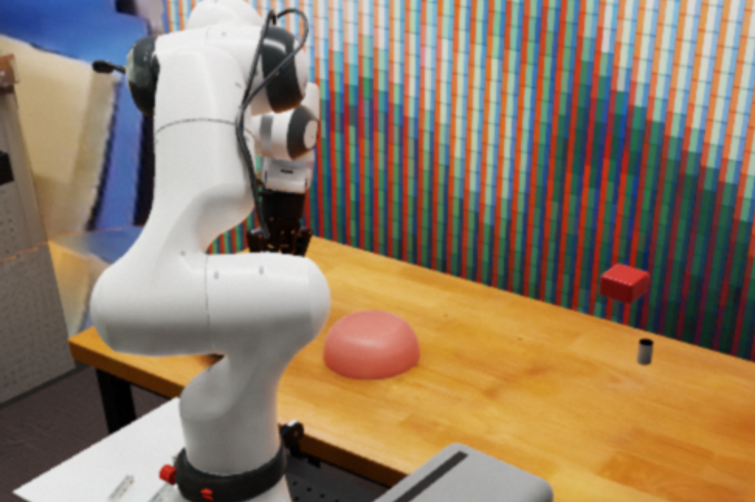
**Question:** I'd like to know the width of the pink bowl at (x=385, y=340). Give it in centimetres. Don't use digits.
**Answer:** Sixteen centimetres

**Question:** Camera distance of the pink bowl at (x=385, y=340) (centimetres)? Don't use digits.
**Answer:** One hundred seventy-six centimetres

